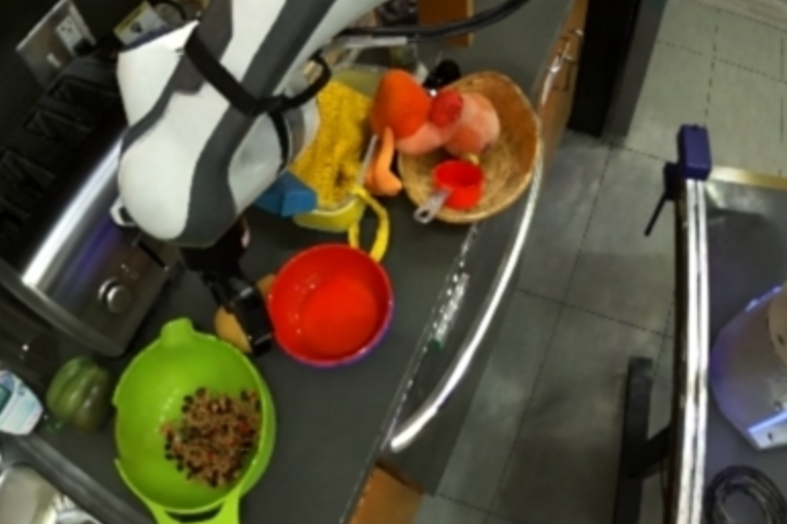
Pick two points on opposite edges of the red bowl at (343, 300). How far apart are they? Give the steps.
Actual size ≈ 13.6 cm
Edges: (329, 244), (329, 364)
Apparent size = 364 - 244 = 120 px
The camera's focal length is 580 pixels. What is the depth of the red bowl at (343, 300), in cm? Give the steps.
Depth = focal length × actual size / apparent size = 580 × 13.6 / 120 = 65.7 cm
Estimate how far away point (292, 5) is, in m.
0.257
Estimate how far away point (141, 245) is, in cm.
59.2
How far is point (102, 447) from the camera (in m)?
0.565
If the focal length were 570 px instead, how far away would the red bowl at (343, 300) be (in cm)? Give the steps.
Depth = focal length × actual size / apparent size = 570 × 13.6 / 120 = 64.6 cm
